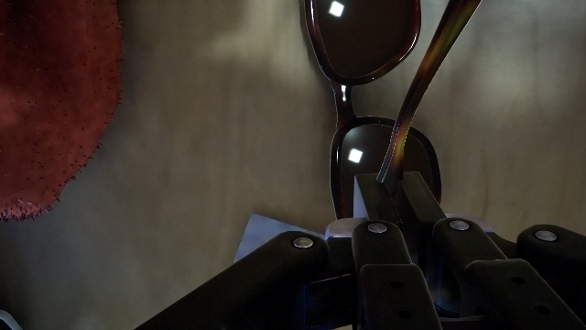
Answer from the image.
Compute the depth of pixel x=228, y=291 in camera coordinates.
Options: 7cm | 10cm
10cm
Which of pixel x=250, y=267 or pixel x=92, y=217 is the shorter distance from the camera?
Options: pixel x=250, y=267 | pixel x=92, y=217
pixel x=250, y=267
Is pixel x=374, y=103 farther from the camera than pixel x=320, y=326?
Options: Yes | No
Yes
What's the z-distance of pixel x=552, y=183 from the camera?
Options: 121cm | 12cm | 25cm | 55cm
25cm
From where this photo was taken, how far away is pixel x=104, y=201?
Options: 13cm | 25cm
25cm
